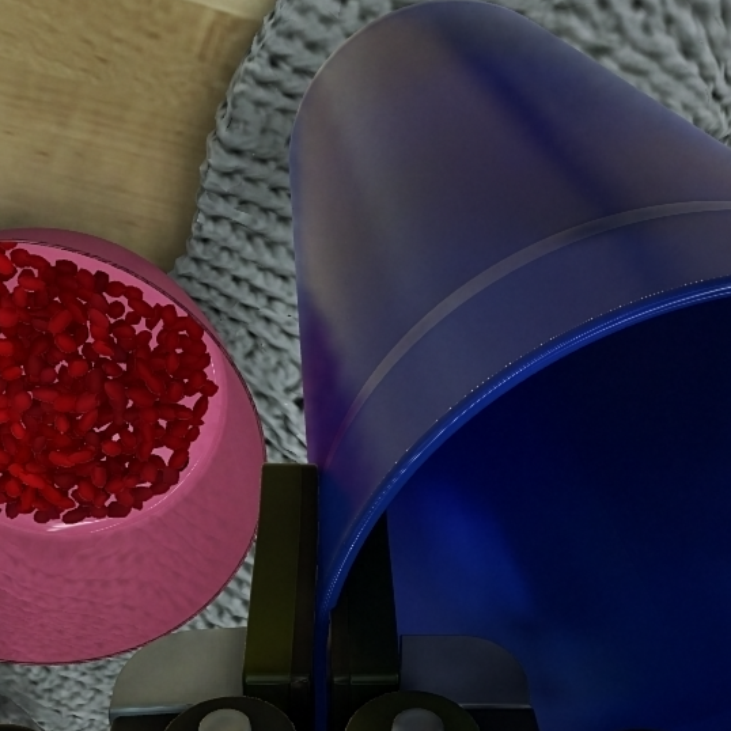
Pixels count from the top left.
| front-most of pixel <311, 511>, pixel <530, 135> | pixel <311, 511> |
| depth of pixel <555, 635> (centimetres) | 19 |
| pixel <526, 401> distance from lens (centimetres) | 24 |
